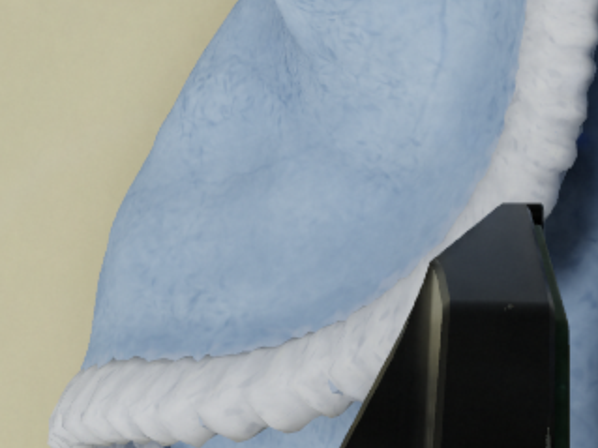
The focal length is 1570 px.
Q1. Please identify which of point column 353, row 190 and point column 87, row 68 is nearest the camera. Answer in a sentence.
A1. That's point column 353, row 190.

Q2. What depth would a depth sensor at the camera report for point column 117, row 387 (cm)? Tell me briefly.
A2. Maybe 18.5 centimeters.

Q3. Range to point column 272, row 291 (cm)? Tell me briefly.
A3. Approximately 18.1 centimeters.

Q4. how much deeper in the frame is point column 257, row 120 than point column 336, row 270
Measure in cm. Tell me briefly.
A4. Roughly 2.9 centimeters farther from the camera.

